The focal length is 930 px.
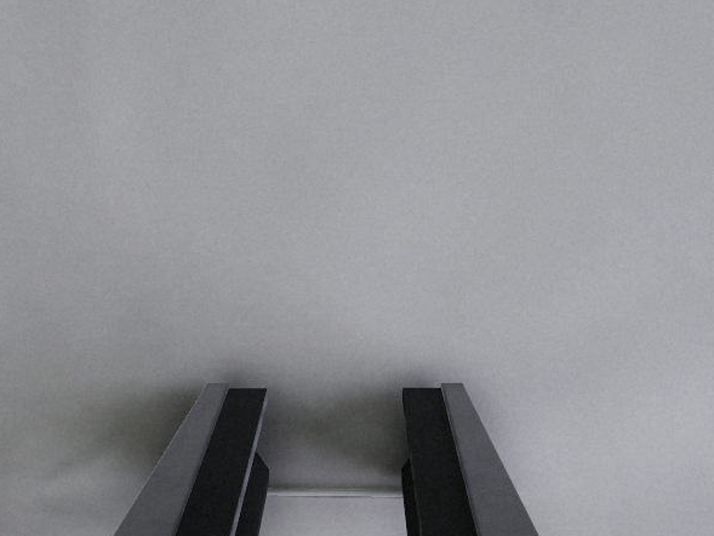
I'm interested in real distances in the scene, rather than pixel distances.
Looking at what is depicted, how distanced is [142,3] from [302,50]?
0.034 metres

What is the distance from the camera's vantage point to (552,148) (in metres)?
0.188

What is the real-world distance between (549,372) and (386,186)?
0.050 metres

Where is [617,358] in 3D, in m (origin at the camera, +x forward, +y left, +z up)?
(0.188, -0.053, -0.018)

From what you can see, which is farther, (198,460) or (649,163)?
(649,163)

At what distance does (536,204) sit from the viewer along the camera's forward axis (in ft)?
0.618

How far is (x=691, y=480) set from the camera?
7.38 inches

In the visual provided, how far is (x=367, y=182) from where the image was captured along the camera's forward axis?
0.618ft

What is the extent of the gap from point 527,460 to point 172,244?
3.32 inches

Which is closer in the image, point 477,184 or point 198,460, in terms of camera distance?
point 198,460

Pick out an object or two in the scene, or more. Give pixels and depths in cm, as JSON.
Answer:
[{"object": "thin straight strip", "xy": [295, 492], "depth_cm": 18.5}]

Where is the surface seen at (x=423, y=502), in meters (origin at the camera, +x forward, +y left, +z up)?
(0.136, -0.010, -0.035)

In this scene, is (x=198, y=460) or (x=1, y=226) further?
(x=1, y=226)

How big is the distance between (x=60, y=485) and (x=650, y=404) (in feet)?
0.396

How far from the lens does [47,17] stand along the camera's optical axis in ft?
0.619

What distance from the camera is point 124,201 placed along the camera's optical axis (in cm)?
18.8

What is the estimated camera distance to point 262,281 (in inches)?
7.40

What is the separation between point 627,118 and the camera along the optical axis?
7.42 inches
